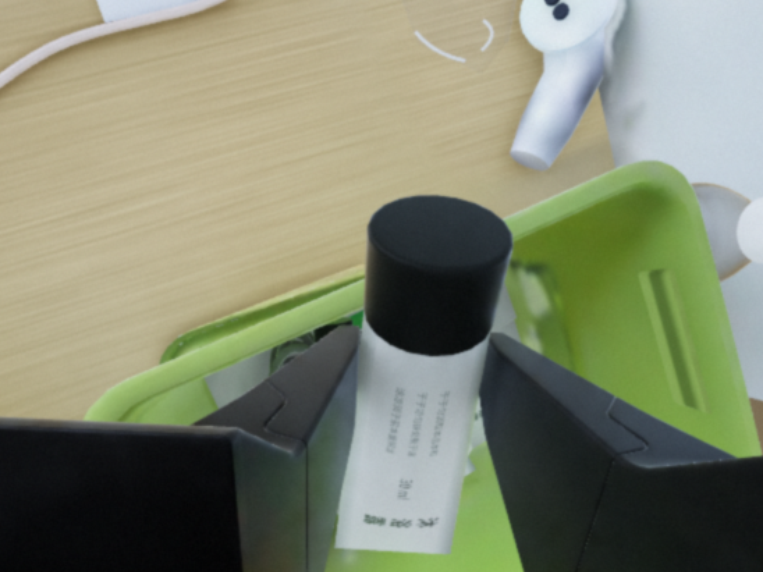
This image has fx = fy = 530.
my fingertips and the pink charging cable at x=32, y=57, less than 14 cm apart? Return a boolean. Answer: false
alignment move for the white handheld gadget at x=556, y=118? Answer: Needs 10.9 cm to the right and 2.4 cm up to point at the white handheld gadget at x=556, y=118.
Along the tool's pointing axis, how far past the tip is the white handheld gadget at x=556, y=118? Answer: Roughly 27.2 cm.
